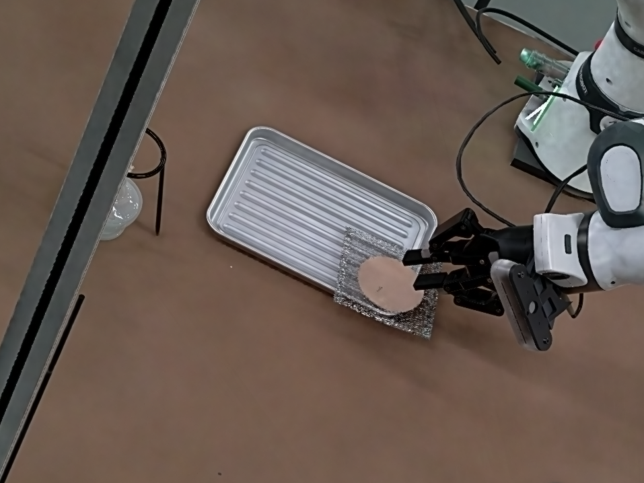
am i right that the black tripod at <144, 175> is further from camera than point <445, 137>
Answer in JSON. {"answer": false}
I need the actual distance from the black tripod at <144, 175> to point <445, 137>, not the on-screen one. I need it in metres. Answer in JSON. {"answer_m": 0.53}
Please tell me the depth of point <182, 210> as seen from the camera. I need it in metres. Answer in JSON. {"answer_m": 2.52}
